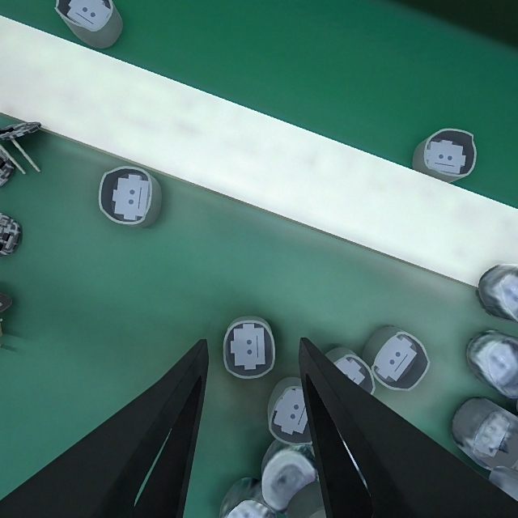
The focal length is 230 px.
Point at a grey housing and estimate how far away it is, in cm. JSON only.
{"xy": [127, 194], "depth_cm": 11.4}
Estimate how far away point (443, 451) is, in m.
0.045
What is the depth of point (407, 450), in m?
0.045
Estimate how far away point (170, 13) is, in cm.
13.0
